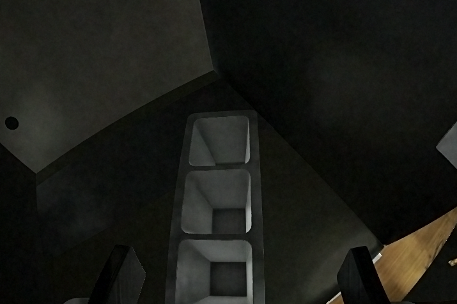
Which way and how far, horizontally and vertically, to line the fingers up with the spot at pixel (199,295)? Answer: 0.027 metres to the left and 0.066 metres down, roughly.
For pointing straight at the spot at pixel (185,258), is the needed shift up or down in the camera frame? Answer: Down, in its own frame.
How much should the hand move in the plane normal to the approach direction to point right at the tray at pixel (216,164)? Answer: The in-plane displacement from the gripper axis to the tray at pixel (216,164) amounts to 0.024 metres to the left and 0.029 metres down.
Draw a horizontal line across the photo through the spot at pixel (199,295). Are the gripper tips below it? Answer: No.
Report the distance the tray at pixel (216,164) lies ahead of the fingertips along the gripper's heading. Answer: Around 0.114 metres forward.
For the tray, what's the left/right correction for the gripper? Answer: 0.024 metres to the left, more or less.
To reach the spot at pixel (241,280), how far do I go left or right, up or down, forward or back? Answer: Looks like 0.001 metres to the left, 0.075 metres down and 0.028 metres forward.
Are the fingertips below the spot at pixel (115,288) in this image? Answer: No.
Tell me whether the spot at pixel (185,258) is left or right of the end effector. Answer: Left!
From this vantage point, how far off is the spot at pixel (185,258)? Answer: Maybe 0.116 metres.
